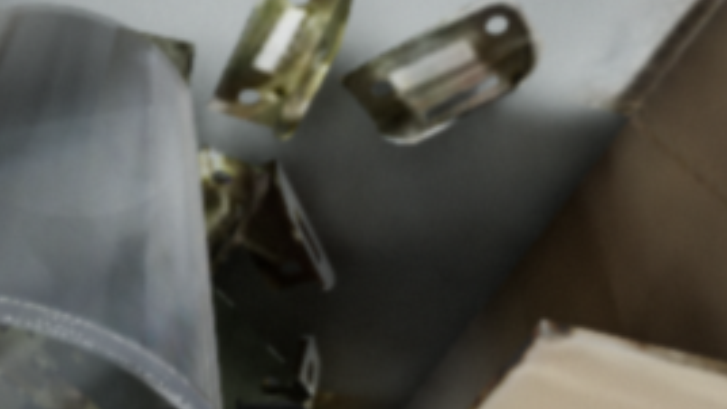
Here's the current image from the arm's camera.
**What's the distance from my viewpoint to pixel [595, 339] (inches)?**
7.0 in.

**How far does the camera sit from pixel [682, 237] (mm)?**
268 mm.

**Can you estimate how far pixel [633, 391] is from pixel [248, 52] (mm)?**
128 mm.

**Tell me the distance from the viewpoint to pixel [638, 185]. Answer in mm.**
289 mm.

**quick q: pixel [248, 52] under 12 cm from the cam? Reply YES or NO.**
NO.

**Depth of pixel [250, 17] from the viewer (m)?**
0.274 m.

